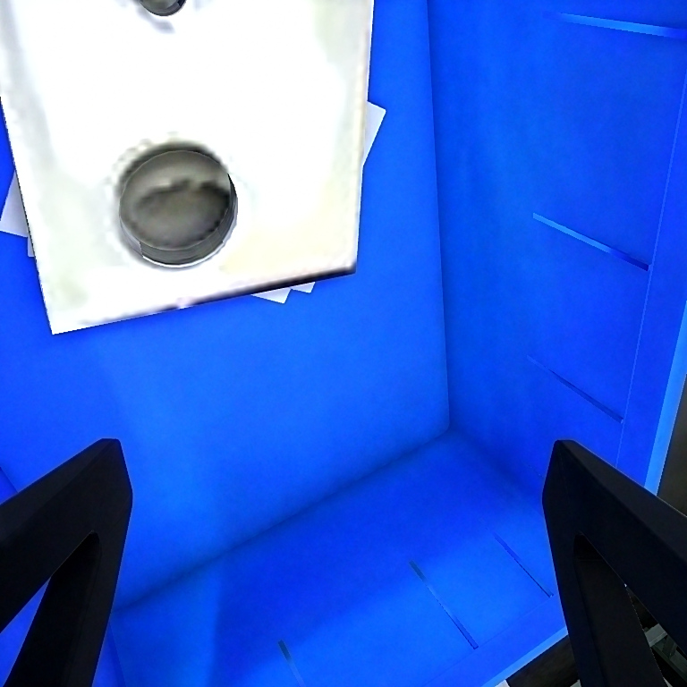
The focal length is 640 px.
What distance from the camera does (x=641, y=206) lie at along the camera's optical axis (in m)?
0.272

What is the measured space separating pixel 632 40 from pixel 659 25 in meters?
0.013

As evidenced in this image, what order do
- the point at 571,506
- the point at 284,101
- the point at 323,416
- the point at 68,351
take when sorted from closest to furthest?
the point at 571,506
the point at 284,101
the point at 68,351
the point at 323,416

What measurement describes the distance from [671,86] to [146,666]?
0.422m

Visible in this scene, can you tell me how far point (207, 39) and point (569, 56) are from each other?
5.99 inches

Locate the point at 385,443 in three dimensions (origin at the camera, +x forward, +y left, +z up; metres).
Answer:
(0.491, -0.032, -0.076)

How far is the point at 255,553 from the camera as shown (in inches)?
18.04

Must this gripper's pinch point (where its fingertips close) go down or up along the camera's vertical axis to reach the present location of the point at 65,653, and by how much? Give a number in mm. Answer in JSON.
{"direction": "down", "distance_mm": 22}

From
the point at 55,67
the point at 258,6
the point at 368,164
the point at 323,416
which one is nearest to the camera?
the point at 55,67

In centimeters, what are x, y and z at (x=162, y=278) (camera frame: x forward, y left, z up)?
(30.6, 8.7, 3.1)

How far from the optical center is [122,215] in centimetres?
30.0

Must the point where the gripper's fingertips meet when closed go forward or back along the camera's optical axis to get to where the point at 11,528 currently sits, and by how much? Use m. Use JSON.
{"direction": "back", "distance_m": 0.034}

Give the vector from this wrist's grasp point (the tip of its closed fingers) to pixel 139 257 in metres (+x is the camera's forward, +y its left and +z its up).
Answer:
(0.188, 0.093, 0.060)

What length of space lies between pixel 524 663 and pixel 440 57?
353mm

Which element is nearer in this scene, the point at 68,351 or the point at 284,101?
the point at 284,101

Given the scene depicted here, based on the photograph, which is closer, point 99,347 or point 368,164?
point 99,347

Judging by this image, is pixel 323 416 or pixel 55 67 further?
pixel 323 416

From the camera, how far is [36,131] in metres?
0.250

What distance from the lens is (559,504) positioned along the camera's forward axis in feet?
0.332

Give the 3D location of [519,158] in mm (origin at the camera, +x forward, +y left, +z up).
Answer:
(323, -89, 93)

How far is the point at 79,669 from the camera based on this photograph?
3.52 inches

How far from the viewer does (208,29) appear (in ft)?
0.863

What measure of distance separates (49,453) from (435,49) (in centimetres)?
30.2

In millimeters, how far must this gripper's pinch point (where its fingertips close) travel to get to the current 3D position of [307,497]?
383

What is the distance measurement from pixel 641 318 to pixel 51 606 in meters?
0.279

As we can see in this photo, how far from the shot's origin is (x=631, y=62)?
248mm

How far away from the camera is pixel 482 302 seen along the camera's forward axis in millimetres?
406
